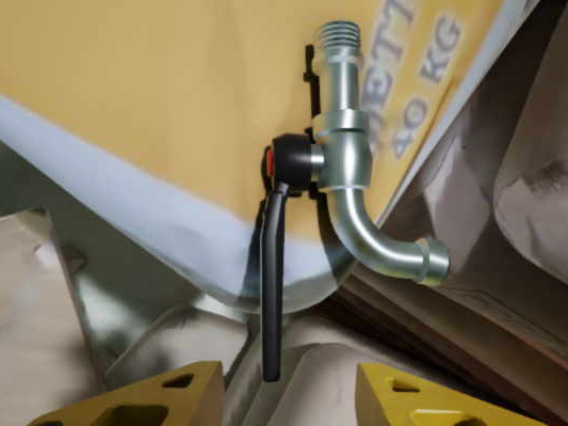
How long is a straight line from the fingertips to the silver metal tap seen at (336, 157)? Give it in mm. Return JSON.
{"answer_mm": 67}
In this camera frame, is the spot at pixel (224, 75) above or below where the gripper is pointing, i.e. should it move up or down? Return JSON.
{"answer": "up"}
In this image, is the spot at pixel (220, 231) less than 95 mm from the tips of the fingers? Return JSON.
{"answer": true}
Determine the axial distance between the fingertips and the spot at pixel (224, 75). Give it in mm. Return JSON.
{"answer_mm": 77}
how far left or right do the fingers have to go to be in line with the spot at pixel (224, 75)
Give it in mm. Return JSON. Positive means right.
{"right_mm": -22}
